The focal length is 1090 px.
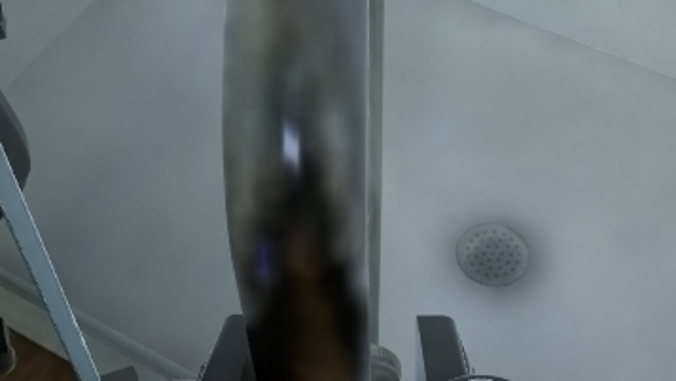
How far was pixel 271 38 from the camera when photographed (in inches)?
5.11

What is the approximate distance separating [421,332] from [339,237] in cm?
4.6

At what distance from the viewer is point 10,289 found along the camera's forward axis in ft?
4.603

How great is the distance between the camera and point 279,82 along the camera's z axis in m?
0.130

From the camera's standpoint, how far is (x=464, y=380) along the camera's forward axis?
14.9 cm

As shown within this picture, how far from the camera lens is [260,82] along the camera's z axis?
0.427ft

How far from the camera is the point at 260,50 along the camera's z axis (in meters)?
0.130

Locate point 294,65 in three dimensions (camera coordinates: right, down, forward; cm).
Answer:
(-0.5, -1.5, 12.9)

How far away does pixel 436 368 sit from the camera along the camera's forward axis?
0.162 metres

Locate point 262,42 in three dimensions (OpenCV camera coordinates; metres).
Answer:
(-0.009, -0.018, 0.130)

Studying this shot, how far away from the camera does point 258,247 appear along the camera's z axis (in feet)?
0.453

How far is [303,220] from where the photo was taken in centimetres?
13.5

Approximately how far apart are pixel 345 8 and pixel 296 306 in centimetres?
4.0

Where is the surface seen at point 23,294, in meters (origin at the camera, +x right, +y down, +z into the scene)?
(-0.393, 0.129, 1.392)
